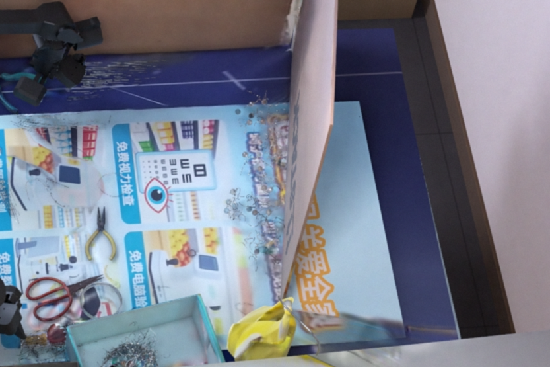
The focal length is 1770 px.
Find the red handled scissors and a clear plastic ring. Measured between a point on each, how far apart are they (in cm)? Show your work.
Red handled scissors: pixel (76, 286), depth ≈ 363.9 cm
Clear plastic ring: pixel (90, 300), depth ≈ 362.9 cm
Gap in the image plane ≈ 4.1 cm
Depth gap = 363.9 - 362.9 = 1.0 cm
Total distance = √(gap in the image plane² + depth gap²) = √(4.1² + 1.0²) = 4.2 cm
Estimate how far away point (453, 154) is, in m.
4.833
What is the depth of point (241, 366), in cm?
336.2
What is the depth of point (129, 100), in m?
3.911
